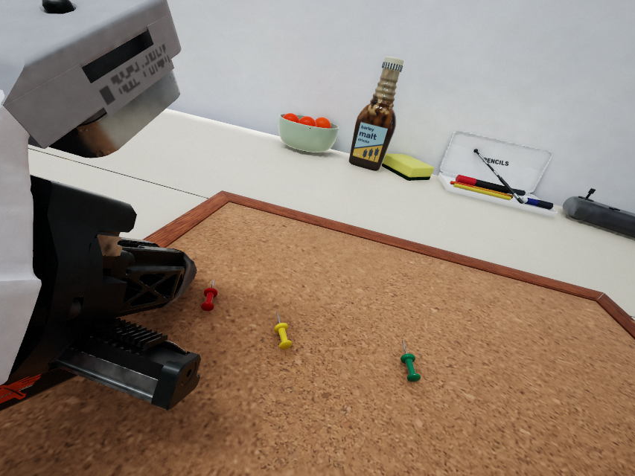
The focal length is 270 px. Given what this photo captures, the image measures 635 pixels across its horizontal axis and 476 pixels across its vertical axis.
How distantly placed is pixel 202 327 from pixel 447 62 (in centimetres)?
62.4

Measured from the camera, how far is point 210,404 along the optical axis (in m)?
0.116

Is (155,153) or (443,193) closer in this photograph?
(155,153)

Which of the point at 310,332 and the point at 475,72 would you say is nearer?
the point at 310,332

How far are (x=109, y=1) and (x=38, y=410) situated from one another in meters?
0.140

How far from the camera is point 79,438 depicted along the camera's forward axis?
98mm

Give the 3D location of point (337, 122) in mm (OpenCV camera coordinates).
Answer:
(46, -261, 614)

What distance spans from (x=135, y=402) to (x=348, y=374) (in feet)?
0.311

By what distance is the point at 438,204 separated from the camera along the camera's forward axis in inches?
17.62

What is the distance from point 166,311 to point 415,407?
14.0cm

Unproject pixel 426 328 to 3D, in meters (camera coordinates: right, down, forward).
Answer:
(0.072, 0.060, 0.179)

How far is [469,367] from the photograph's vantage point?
0.158m

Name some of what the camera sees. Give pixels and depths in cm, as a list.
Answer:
- pale green bowl (309, 140): 53.3 cm
- yellow sponge (403, 161): 54.8 cm
- dark sauce bottle (377, 135): 51.2 cm

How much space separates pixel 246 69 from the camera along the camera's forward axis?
0.604 m

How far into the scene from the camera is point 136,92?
0.241 feet

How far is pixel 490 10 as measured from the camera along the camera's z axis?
47.8 cm

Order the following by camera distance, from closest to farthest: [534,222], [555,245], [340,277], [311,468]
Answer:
[311,468], [340,277], [555,245], [534,222]

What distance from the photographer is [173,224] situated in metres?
0.222
